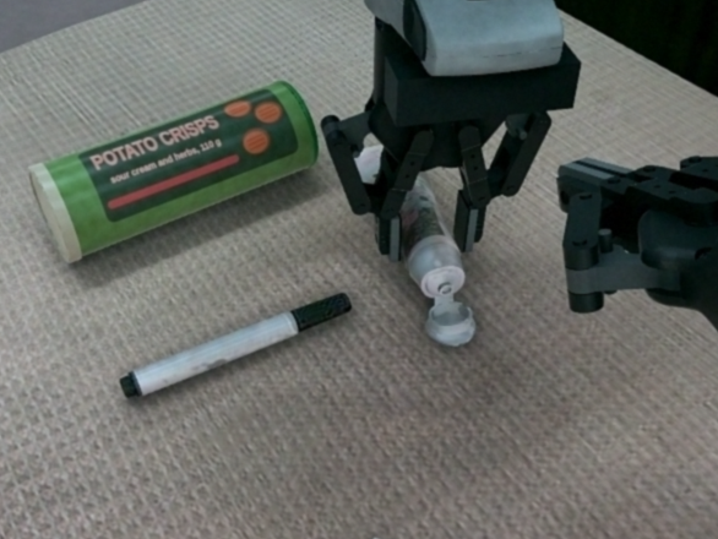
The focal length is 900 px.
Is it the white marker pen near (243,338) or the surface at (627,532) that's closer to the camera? The surface at (627,532)
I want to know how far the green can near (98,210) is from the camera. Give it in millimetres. Approx. 572 millimetres
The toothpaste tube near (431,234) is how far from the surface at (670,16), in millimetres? Approx. 570 millimetres
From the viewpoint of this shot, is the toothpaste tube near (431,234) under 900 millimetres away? Yes
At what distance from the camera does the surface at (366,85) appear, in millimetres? Approx. 754 millimetres
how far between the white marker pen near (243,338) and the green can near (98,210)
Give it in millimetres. Approx. 128 millimetres
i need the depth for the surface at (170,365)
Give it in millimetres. Approx. 524 millimetres
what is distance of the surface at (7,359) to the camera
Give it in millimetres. Approx. 550 millimetres
